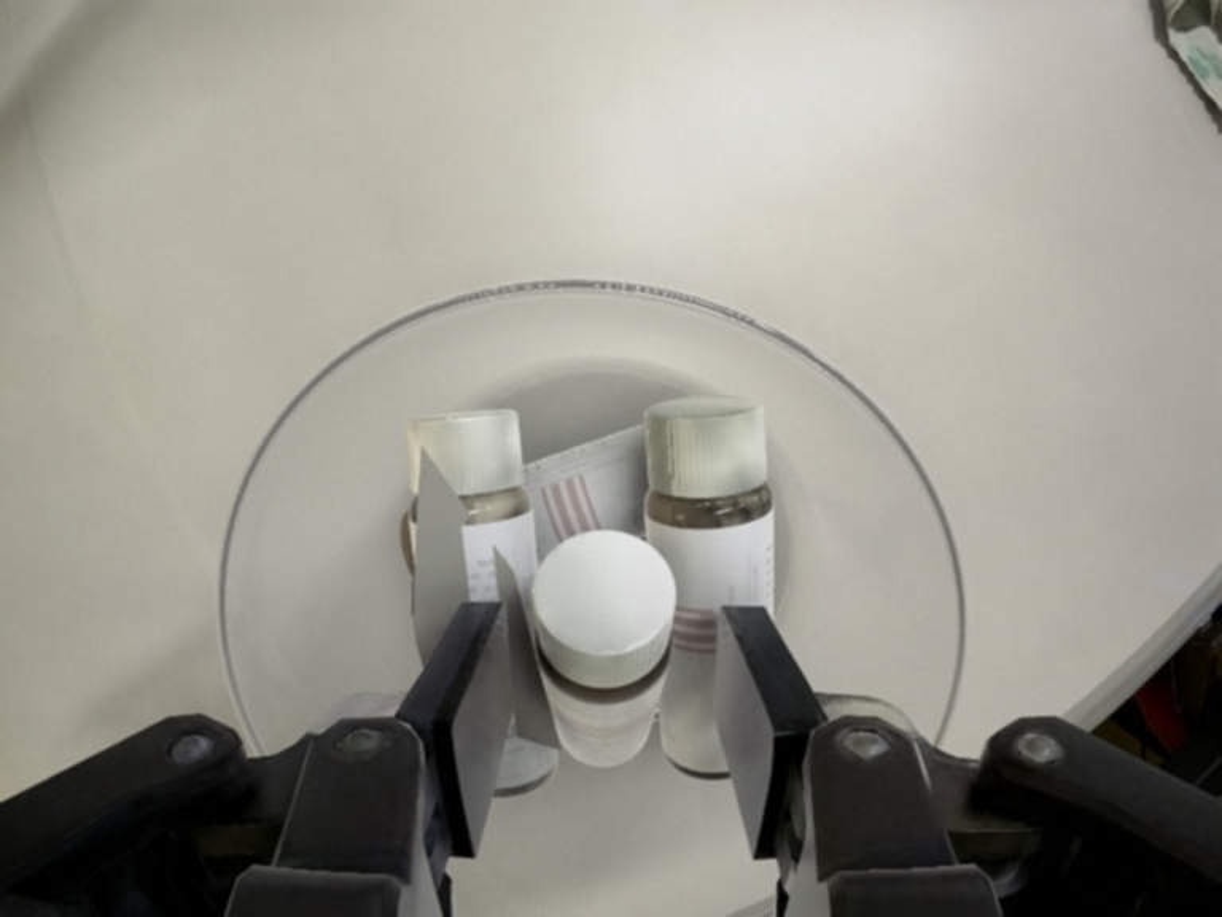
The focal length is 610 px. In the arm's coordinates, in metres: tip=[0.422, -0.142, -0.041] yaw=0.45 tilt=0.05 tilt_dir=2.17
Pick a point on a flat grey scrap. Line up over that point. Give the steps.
Flat grey scrap: pixel (436, 550)
Going straight down, the gripper lands at: (613, 611)
Offset right in the picture: about -0.031 m
Offset up in the picture: about 0.017 m
Picture right, in the arm's axes = (cos(yaw), sin(yaw)) = (cos(0.45), sin(0.45)) = (0.900, 0.435)
Picture up, in the arm's axes = (-sin(yaw), cos(yaw)) = (-0.435, 0.900)
Move = offset right * picture right + offset up * picture up = -0.031 * (0.900, 0.435) + 0.017 * (-0.435, 0.900) = (-0.035, 0.002) m
New position = tip + move = (0.422, -0.142) + (-0.035, 0.002) = (0.387, -0.140) m
Length of the move = sqrt((-0.035)^2 + 0.002^2) = 0.035 m
Lined up already (within 0.02 m)? 0.035 >= 0.02, so no
